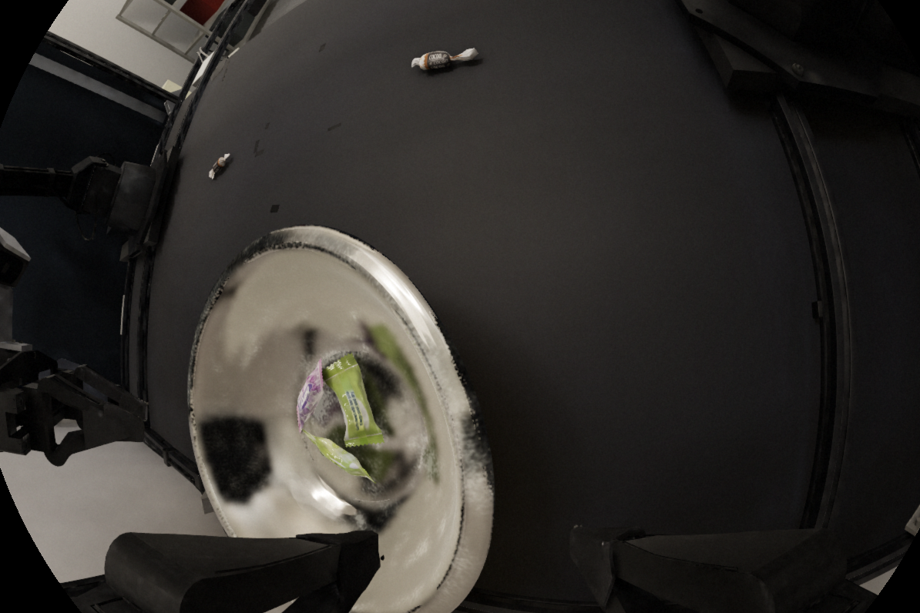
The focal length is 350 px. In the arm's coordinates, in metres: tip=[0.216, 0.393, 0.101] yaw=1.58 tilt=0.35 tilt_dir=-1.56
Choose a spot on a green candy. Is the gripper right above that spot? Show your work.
Green candy: pixel (349, 379)
Going straight down, the gripper lands at: (534, 448)
Error right in the picture ≈ -0.123 m
Error up in the picture ≈ 0.038 m
Picture right, in the arm's axes = (cos(yaw), sin(yaw)) = (cos(1.58), sin(1.58)) = (-0.009, 1.000)
Picture up, in the arm's axes = (-sin(yaw), cos(yaw)) = (-1.000, -0.009)
Move = error right × picture right + error up × picture up = -0.123 × (-0.009, 1.000) + 0.038 × (-1.000, -0.009) = (-0.037, -0.123) m
Target = tip + move = (0.216, 0.393) + (-0.037, -0.123) = (0.179, 0.270) m
Length of the move = √((-0.037)² + (-0.123)²) = 0.128 m
Lined up (within 0.02 m)? 0.128 ≥ 0.02, so no
